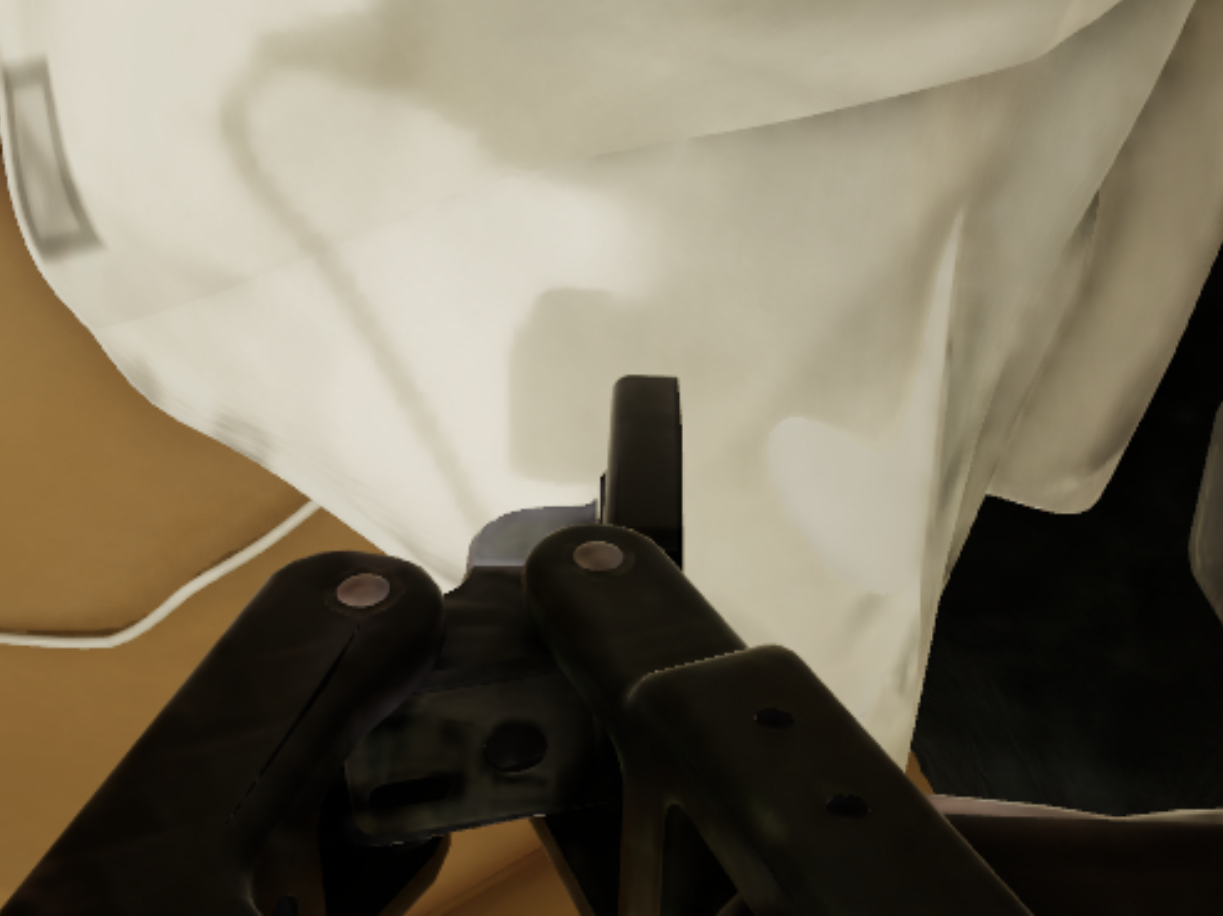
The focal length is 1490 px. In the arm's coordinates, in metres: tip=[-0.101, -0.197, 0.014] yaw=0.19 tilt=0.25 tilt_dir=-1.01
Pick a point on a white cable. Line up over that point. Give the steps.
White cable: pixel (293, 522)
Spot straight below the gripper: (826, 105)
Error right in the picture ≈ -0.122 m
Error up in the picture ≈ -0.195 m
Picture right, in the arm's axes = (cos(yaw), sin(yaw)) = (cos(0.19), sin(0.19)) = (0.982, 0.189)
Picture up, in the arm's axes = (-sin(yaw), cos(yaw)) = (-0.189, 0.982)
Move = error right × picture right + error up × picture up = -0.122 × (0.982, 0.189) + (-0.195) × (-0.189, 0.982) = (-0.083, -0.215) m
Goal = tip + move = (-0.101, -0.197) + (-0.083, -0.215) = (-0.184, -0.412) m
Distance to move = √((-0.083)² + (-0.215)²) = 0.230 m
Already lined up (within 0.02 m)? 0.230 ≥ 0.02, so no
